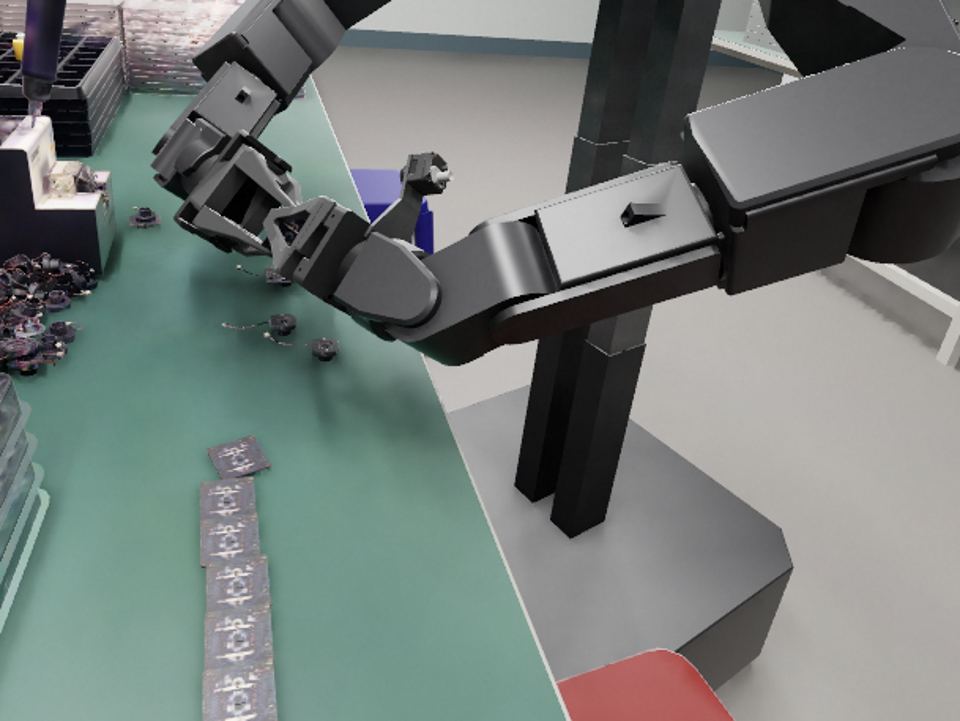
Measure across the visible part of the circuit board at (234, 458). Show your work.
True size ≈ 3.8 cm
Edge pixels: (214, 465), (263, 449)
Size in pixels = sqrt((263 - 214)^2 + (465 - 449)^2) = 52 px
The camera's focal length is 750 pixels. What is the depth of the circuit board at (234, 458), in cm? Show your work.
Depth = focal length * true size / size in pixels = 750 * 3.8 / 52 = 54.8 cm
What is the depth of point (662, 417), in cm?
198.5
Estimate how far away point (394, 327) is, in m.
0.503
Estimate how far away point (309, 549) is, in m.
0.511
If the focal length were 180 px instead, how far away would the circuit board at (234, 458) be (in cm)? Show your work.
Depth = focal length * true size / size in pixels = 180 * 3.8 / 52 = 13.2 cm
